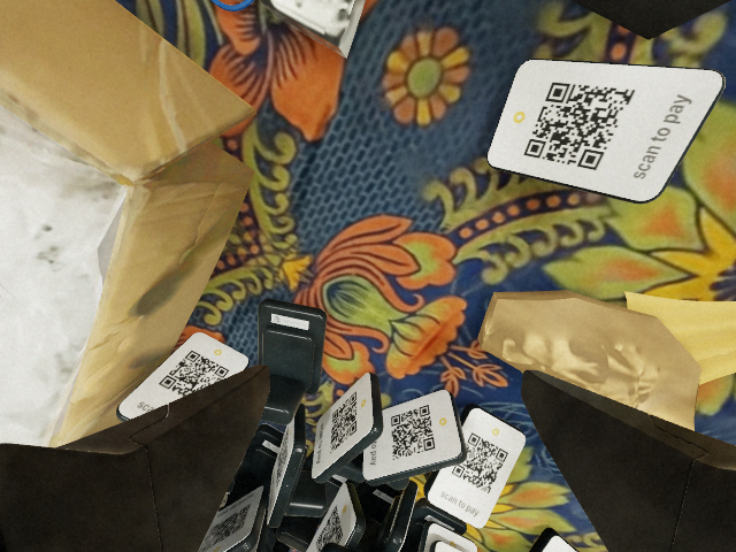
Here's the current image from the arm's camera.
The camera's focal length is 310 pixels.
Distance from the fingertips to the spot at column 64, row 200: 306 mm.
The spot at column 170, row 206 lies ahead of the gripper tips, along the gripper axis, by 181 mm.
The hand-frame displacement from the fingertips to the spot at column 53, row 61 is 249 mm left, 170 mm up and 157 mm forward.
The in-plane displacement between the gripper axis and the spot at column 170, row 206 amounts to 188 mm left and 64 mm up.
